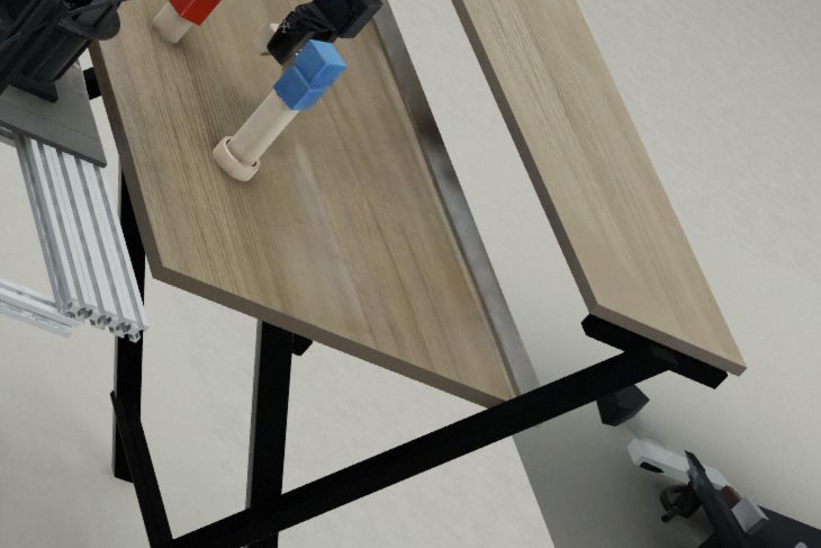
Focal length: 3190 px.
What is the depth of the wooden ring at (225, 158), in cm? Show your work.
Actual size ≈ 4.2 cm
Edge pixels: (218, 145), (253, 175)
Apparent size = sqrt((253 - 218)^2 + (175 - 145)^2) = 46 px
Depth = focal length * actual size / apparent size = 3190 * 4.2 / 46 = 291.3 cm
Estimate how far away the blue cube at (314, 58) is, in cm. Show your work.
Actual size ≈ 4.2 cm
Edge pixels: (302, 47), (337, 78)
Apparent size = sqrt((337 - 302)^2 + (78 - 47)^2) = 47 px
Depth = focal length * actual size / apparent size = 3190 * 4.2 / 47 = 285.1 cm
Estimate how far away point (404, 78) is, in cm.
332.0
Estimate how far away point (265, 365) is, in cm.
284.2
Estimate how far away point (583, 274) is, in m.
2.943
